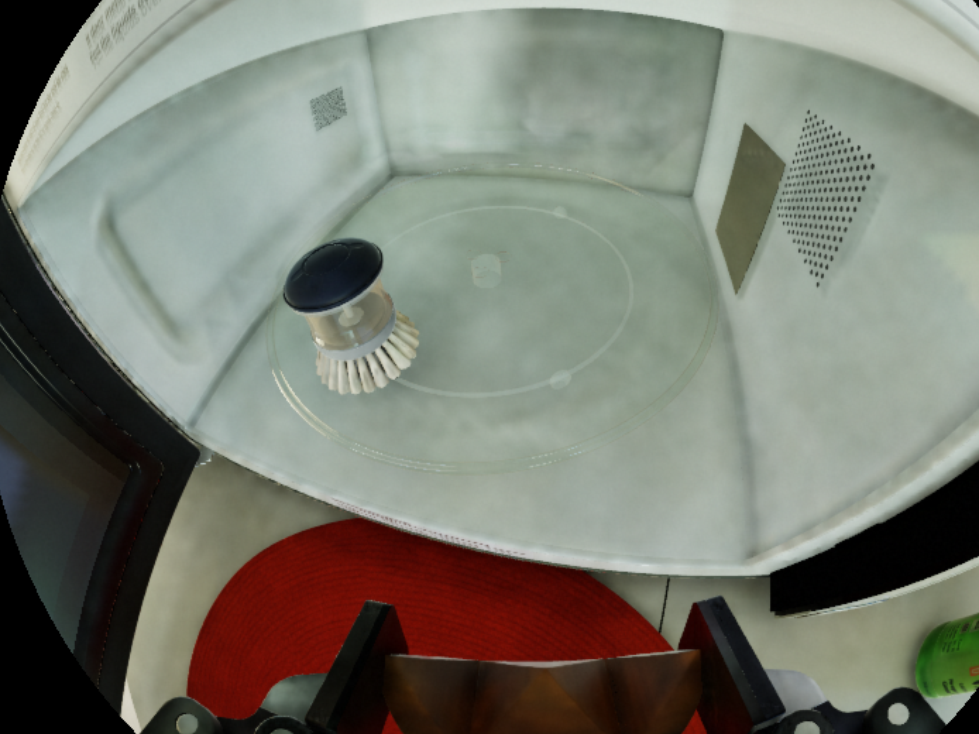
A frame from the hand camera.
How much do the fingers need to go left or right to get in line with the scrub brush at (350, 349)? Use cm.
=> About 10.2 cm left.
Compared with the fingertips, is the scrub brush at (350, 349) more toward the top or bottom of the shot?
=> The scrub brush at (350, 349) is nearer the top of the shot than the fingertips.
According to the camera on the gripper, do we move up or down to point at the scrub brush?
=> Up, in its own frame.
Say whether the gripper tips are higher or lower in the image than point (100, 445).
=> The gripper tips are lower in the image.
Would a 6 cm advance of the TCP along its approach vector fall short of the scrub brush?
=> Yes
